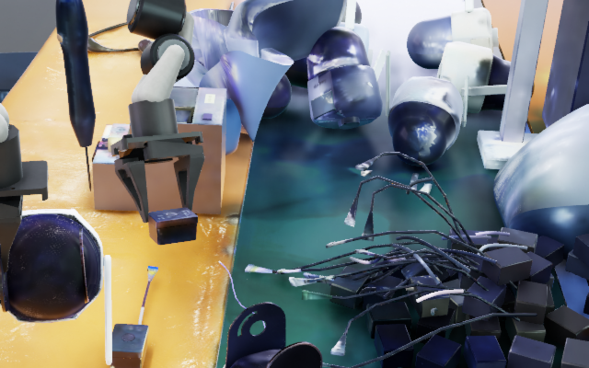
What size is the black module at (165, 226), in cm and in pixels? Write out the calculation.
Actual size: about 5.9 cm
Edge pixels: (149, 229), (196, 223)
Size in the image = sqrt((196 - 149)^2 + (229 - 223)^2) = 47 px
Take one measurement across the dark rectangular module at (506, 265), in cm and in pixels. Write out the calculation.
Actual size: about 6.6 cm
Edge pixels: (482, 271), (532, 259)
Size in the image = sqrt((532 - 482)^2 + (271 - 259)^2) = 51 px
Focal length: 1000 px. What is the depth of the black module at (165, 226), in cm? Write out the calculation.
Depth = focal length * actual size / size in the image = 1000 * 5.9 / 47 = 125.5 cm
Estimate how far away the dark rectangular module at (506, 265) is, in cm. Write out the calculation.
Depth = focal length * actual size / size in the image = 1000 * 6.6 / 51 = 129.4 cm
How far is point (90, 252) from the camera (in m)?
1.048
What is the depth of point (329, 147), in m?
1.716
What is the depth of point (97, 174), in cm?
145.2
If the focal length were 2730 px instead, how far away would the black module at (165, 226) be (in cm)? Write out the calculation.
Depth = focal length * actual size / size in the image = 2730 * 5.9 / 47 = 342.7 cm
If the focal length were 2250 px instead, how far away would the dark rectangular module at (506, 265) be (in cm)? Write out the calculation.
Depth = focal length * actual size / size in the image = 2250 * 6.6 / 51 = 291.2 cm
